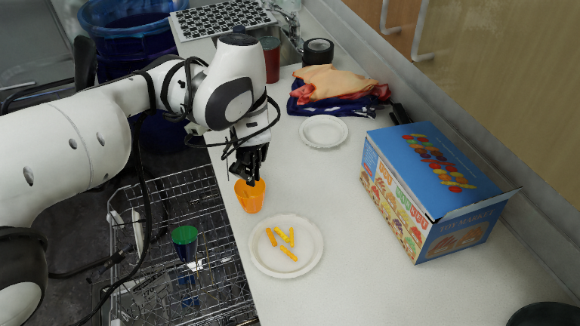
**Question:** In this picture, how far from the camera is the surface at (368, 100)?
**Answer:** 125 centimetres

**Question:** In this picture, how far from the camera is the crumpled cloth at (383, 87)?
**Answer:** 125 centimetres

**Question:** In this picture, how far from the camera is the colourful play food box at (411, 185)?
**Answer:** 80 centimetres

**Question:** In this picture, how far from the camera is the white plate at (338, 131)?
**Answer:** 119 centimetres

